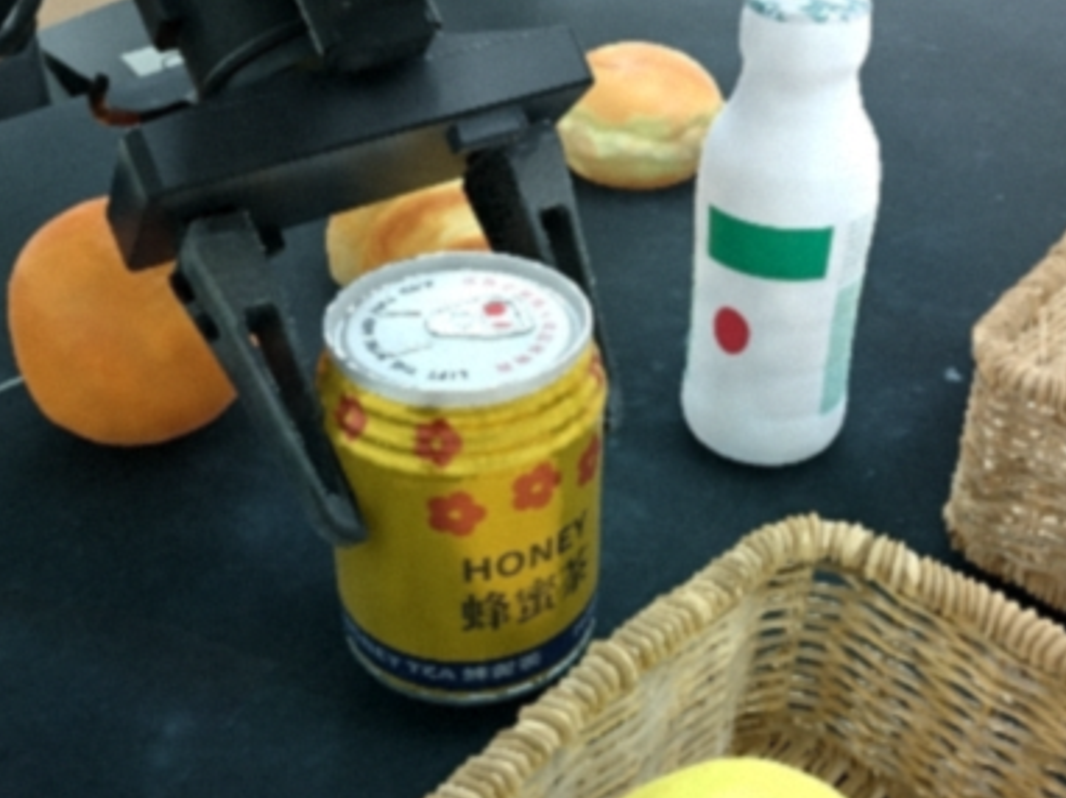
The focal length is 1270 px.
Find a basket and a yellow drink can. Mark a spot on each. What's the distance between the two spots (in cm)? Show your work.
Basket: pixel (726, 590), depth ≈ 24.9 cm
Yellow drink can: pixel (422, 442), depth ≈ 25.3 cm
Gap in the image plane ≈ 6.6 cm
Depth gap = 25.3 - 24.9 = 0.4 cm
Distance = √(gap in the image plane² + depth gap²) = √(6.6² + 0.4²) = 6.6 cm
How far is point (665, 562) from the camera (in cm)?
34.9
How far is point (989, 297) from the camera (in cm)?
46.3
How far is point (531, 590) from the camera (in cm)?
27.7
